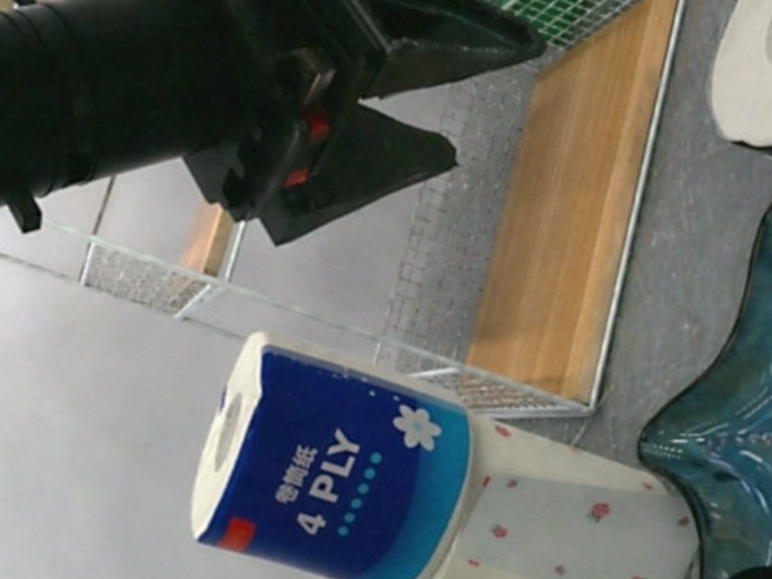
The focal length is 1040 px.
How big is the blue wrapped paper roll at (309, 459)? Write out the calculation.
Real size ≈ 13.7 cm
Endpoints: (210, 428), (464, 508)
Apparent size = √((464 - 210)² + (508 - 428)²) = 266 px
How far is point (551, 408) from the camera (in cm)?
66.1
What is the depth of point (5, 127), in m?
0.286
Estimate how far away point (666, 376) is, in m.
0.568
